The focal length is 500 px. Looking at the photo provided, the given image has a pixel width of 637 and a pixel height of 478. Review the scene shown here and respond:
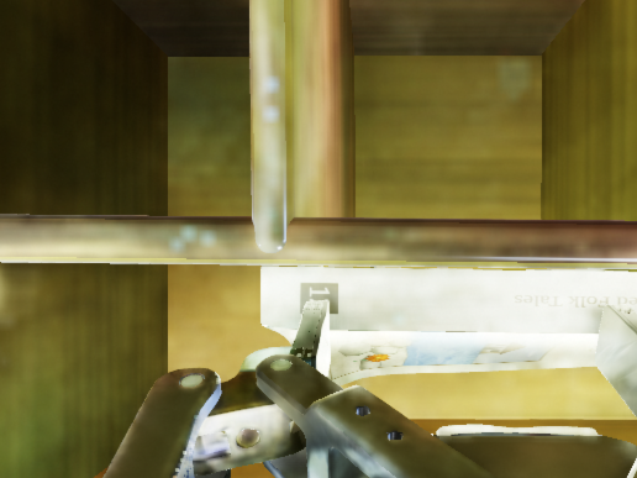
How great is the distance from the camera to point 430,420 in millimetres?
302

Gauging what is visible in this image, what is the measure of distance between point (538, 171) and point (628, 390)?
20.3 cm

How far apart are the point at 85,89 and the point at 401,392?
23.4cm

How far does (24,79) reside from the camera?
0.202 meters

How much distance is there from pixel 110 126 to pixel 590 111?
0.762 feet

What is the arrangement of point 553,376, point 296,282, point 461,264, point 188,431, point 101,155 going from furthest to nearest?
point 553,376
point 101,155
point 296,282
point 188,431
point 461,264

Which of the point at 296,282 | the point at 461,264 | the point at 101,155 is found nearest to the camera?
the point at 461,264

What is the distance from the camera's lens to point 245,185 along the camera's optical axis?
326 mm

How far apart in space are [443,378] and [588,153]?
15.6cm

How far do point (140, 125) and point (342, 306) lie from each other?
0.189m

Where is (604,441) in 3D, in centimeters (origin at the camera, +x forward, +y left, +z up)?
(8.6, -5.4, -3.8)

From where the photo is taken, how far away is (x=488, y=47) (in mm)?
302

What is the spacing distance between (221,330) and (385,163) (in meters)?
0.148

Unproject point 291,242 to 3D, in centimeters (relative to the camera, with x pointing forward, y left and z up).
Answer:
(7.1, 0.3, -0.1)

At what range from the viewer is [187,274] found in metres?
0.327

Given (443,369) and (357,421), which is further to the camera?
(443,369)

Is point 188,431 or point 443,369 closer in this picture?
point 188,431

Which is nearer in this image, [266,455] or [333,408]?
[333,408]

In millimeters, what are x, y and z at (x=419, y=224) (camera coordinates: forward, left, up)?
(70, -14, 2)

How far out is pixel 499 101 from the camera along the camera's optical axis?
1.018ft

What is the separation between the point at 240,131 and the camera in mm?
328

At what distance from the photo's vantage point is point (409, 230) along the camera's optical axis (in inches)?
2.74

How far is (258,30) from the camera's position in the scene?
0.073 m
